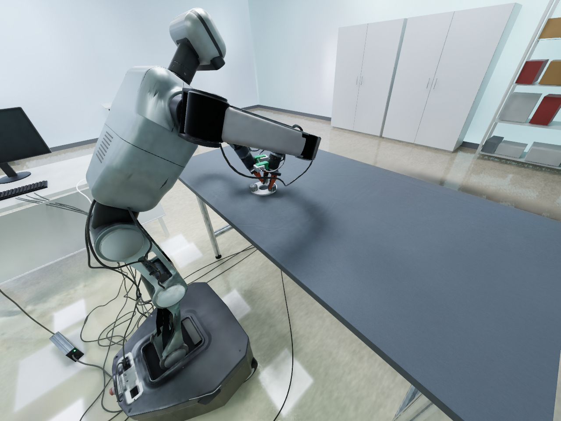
Query: Looking at this photo, what's the depth of the keyboard at (7, 193) (cm)? Round it.
Result: Around 149 cm.
Query: Camera-wise, the charger at (61, 343) or the spot at (70, 189), which is closer?
Result: The charger at (61, 343).
Query: please estimate depth for the spot at (129, 413)
In cm, please. Round it.
Result: Around 87 cm.
Query: Which is more close to camera, the spot at (292, 193) or the spot at (556, 284)?
Result: The spot at (556, 284).
Query: Guess how far the spot at (169, 206) is from the lens. In cm, please. Round it.
Result: Around 268 cm.
Query: What distance is the spot at (168, 159) from the camera at (cm)? Round it.
Result: Around 56 cm.
